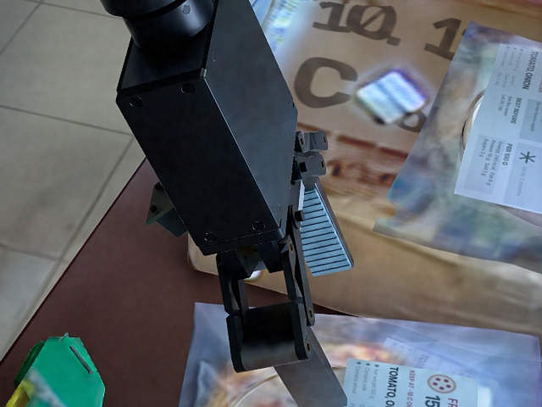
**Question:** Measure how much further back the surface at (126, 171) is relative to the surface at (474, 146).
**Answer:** By about 124.2 cm.

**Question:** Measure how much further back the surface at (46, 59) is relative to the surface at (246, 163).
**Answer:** By about 169.5 cm.

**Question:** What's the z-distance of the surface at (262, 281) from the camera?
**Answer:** Estimated at 81.6 cm.

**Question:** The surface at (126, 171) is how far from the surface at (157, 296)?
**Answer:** approx 122.7 cm

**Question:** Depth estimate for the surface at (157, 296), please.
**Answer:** The camera is 81.8 cm from the surface at (157, 296).

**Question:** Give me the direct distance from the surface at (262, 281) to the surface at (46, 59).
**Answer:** Around 150.6 cm.

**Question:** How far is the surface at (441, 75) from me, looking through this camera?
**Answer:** The camera is 85.5 cm from the surface at (441, 75).

